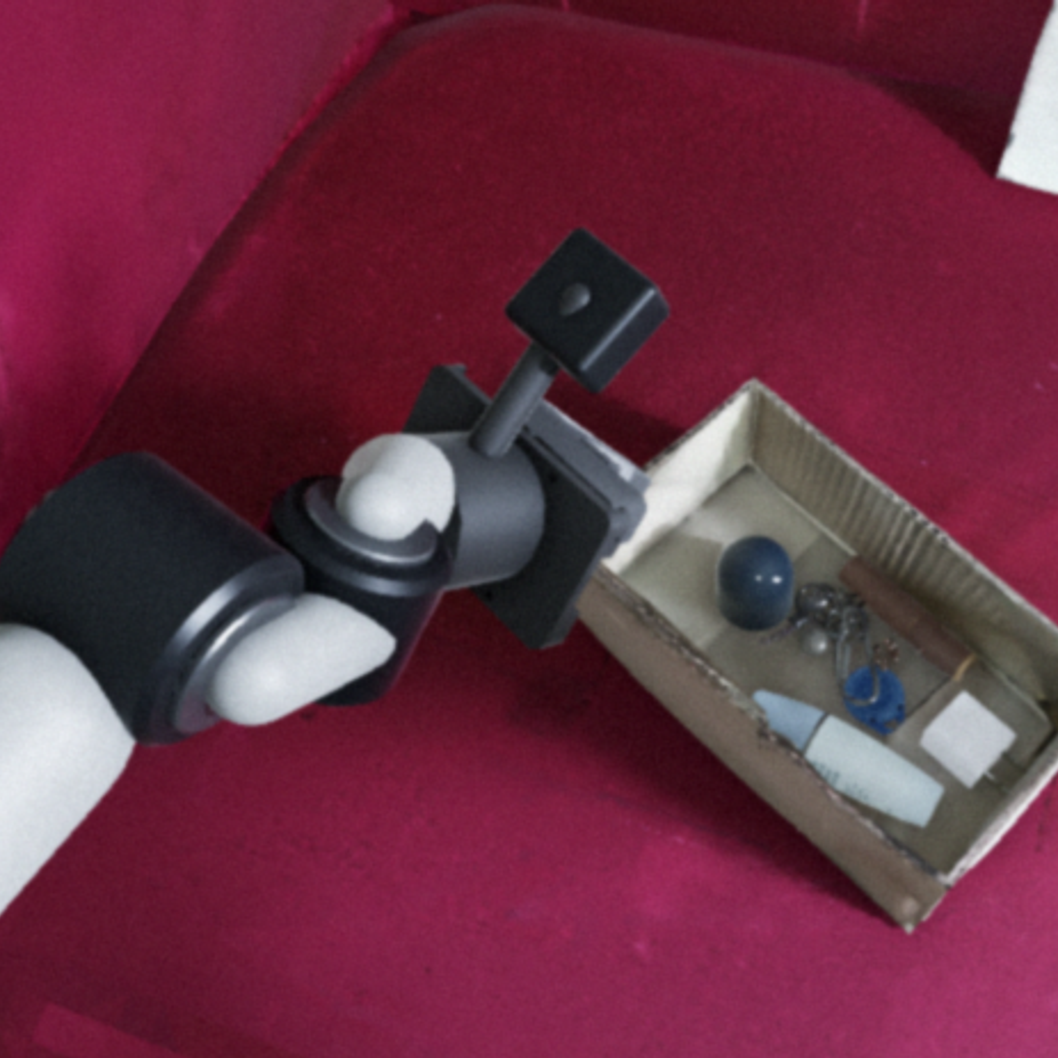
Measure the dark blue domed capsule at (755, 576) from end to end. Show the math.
Physical size ≈ 4.6 cm
Opposite edges: (755, 534), (755, 630)
Size in pixels = 630 - 534 = 96 px
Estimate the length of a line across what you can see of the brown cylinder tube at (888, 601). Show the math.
Physical size ≈ 5.1 cm
Opposite edges: (845, 564), (929, 637)
Size in pixels = √((929 - 845)² + (637 - 564)²) = 111 px
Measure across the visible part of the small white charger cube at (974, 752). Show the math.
Physical size ≈ 3.0 cm
Opposite edges: (955, 775), (1001, 722)
Size in pixels = √((1001 - 955)² + (775 - 722)²) = 70 px
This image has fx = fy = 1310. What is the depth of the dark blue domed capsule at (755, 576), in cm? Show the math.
Depth = focal length × physical size / size in pixels = 1310 × 4.6 / 96 = 62.8 cm
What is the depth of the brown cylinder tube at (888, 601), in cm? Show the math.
Depth = focal length × physical size / size in pixels = 1310 × 5.1 / 111 = 60.2 cm
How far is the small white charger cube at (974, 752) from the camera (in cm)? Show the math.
Depth = focal length × physical size / size in pixels = 1310 × 3.0 / 70 = 56.1 cm
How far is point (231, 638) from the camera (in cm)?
34.1
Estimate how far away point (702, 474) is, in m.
0.620
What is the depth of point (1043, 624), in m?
0.538
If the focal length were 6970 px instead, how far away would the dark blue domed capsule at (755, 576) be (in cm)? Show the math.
Depth = focal length × physical size / size in pixels = 6970 × 4.6 / 96 = 334.0 cm
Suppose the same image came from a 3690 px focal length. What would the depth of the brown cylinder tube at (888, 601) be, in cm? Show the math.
Depth = focal length × physical size / size in pixels = 3690 × 5.1 / 111 = 169.5 cm
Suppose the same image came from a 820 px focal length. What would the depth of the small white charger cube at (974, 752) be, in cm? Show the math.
Depth = focal length × physical size / size in pixels = 820 × 3.0 / 70 = 35.1 cm
